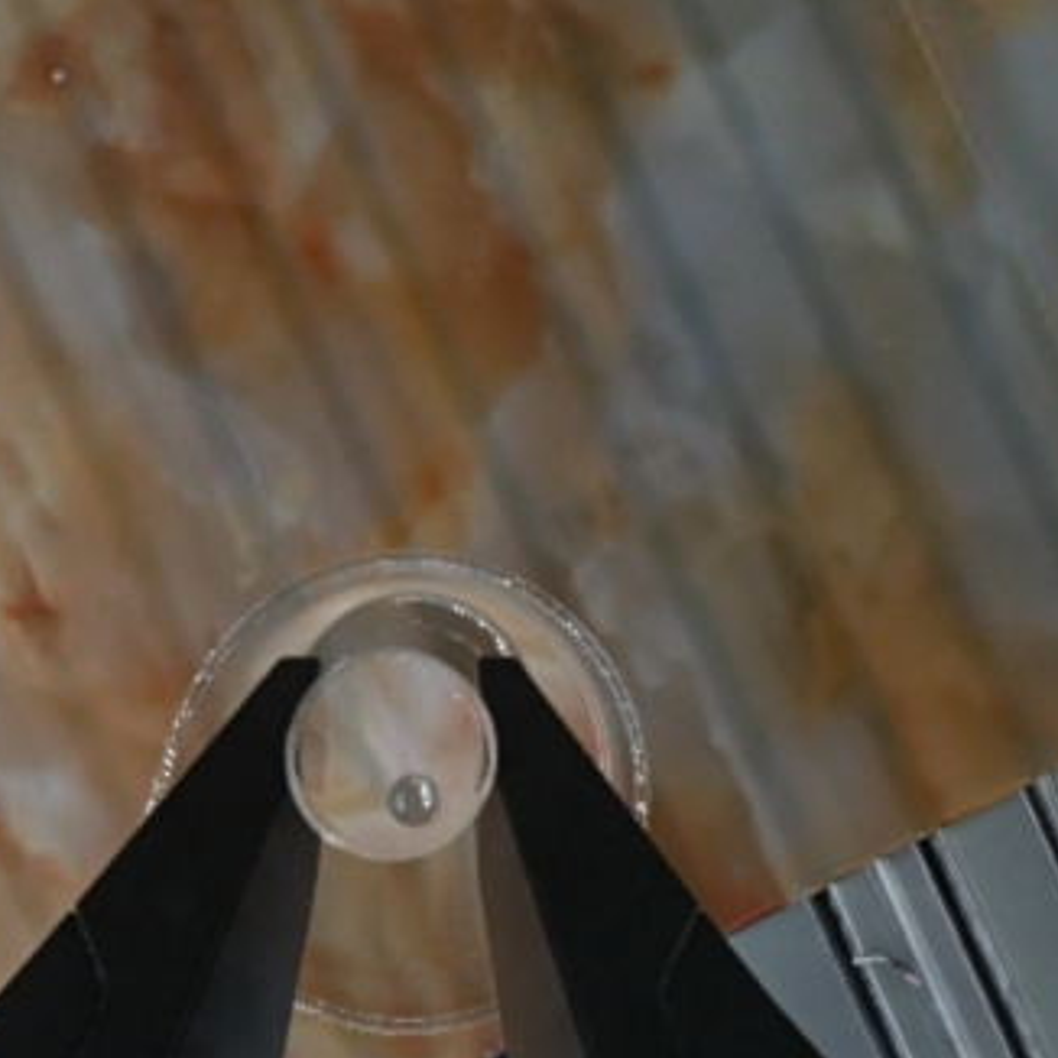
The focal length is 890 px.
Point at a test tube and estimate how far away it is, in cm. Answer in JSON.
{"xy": [413, 793], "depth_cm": 23.7}
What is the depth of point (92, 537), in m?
0.293
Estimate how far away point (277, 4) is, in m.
0.294
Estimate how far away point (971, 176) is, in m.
0.294
